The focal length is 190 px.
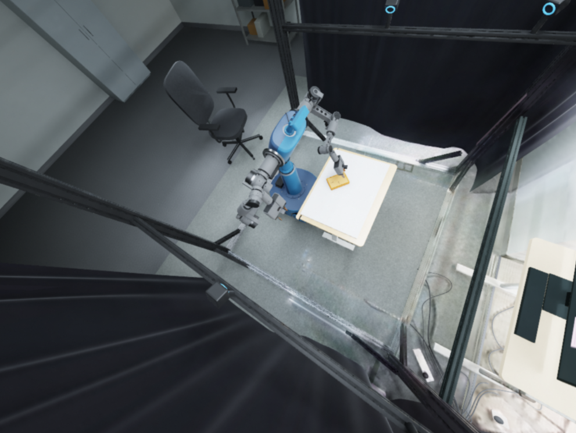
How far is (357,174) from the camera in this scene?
1.662m

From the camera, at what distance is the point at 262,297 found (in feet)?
6.669

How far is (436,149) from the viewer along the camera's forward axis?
7.238 ft

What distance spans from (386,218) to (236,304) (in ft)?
6.207

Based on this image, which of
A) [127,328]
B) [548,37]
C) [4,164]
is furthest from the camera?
[548,37]

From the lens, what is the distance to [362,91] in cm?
215.3

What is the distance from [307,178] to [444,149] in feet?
5.422

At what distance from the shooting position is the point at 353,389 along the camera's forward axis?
0.667 m

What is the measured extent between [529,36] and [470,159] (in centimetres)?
103.5

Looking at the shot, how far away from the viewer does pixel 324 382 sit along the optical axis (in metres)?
1.097

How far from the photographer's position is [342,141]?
8.217 feet

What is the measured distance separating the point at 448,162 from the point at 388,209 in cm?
89.2

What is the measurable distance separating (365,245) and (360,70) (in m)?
1.848

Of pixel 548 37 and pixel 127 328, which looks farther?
pixel 548 37

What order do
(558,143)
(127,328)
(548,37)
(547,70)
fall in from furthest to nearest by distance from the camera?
(558,143) → (547,70) → (548,37) → (127,328)

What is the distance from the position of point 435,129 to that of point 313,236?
68.82 inches

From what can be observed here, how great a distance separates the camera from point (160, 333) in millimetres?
1021

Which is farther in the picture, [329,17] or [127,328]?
[329,17]

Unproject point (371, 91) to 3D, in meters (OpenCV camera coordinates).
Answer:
(0.938, -1.389, 2.098)

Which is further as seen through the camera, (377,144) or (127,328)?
(377,144)

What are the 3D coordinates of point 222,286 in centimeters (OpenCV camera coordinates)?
(-26.3, 28.2, 76.1)

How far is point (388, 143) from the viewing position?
7.767ft

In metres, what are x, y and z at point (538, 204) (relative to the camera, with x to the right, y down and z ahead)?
(2.077, -0.098, 1.541)
